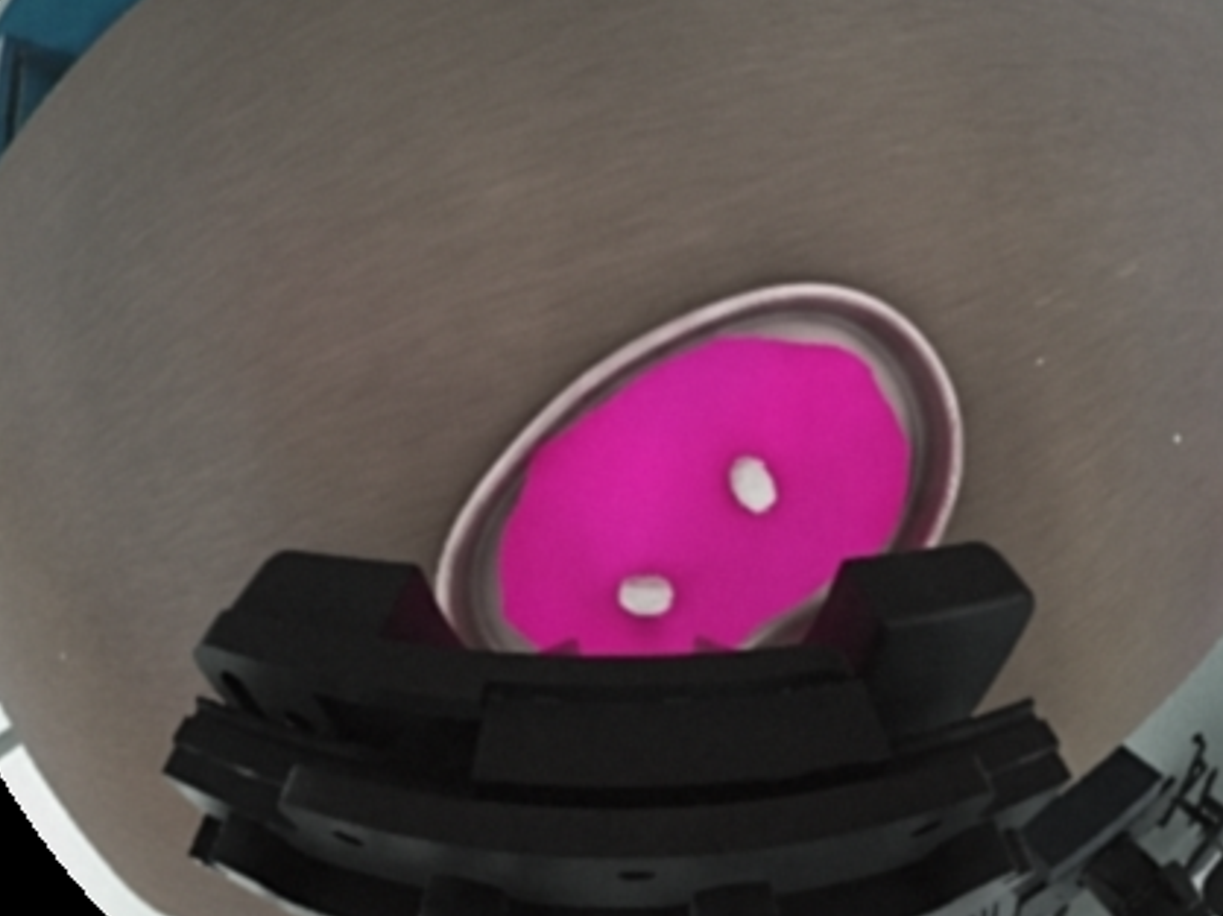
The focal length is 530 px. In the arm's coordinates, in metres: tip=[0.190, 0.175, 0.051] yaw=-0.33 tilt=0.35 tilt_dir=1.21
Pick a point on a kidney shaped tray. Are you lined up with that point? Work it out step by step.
Kidney shaped tray: at (908, 387)
Going straight down, the gripper lands at: (634, 604)
Gap right in the image ~ 0.102 m
Gap up in the image ~ 0.077 m
Image right, in the arm's axes = (cos(yaw), sin(yaw)) = (cos(-0.33), sin(-0.33)) = (0.946, -0.324)
Image up, in the arm's axes = (-sin(yaw), cos(yaw)) = (0.324, 0.946)
Move = gap right * image right + gap up * image up = 0.102 * (0.946, -0.324) + 0.077 * (0.324, 0.946) = (0.121, 0.040) m
New position = tip + move = (0.190, 0.175) + (0.121, 0.040) = (0.311, 0.215) m
Length of the move = sqrt(0.121**2 + 0.040**2) = 0.127 m
Lined up (within 0.02 m)? 0.127 >= 0.02, so no
